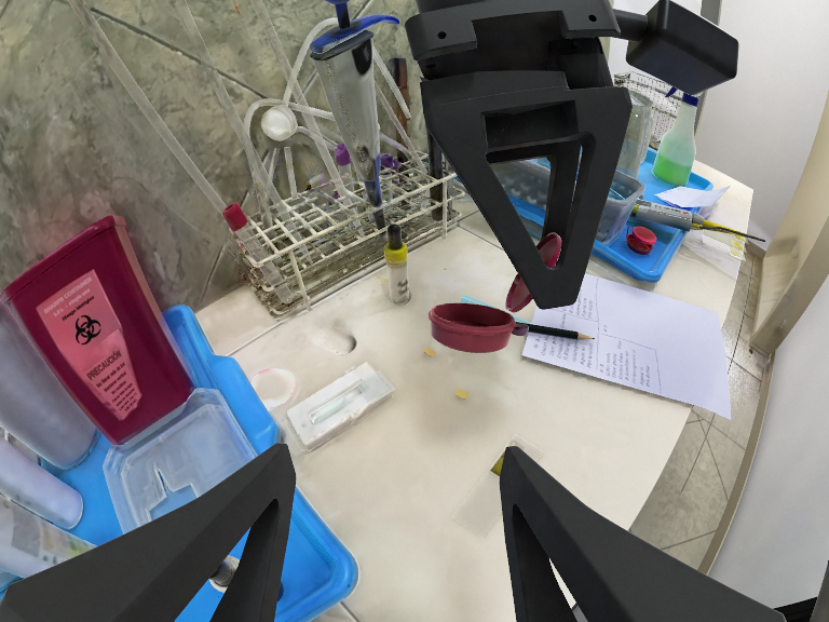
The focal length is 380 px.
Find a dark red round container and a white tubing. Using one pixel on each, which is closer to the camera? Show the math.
Dark red round container: pixel (448, 332), depth ≈ 14.9 cm
White tubing: pixel (279, 119), depth ≈ 29.1 cm
Depths: 14.9 < 29.1
Closer: dark red round container
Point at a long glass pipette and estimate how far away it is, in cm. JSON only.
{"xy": [318, 143], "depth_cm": 30.9}
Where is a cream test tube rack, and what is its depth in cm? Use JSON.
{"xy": [254, 270], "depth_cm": 33.1}
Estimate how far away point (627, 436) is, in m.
0.244
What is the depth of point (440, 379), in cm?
29.4
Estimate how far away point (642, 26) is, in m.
0.106
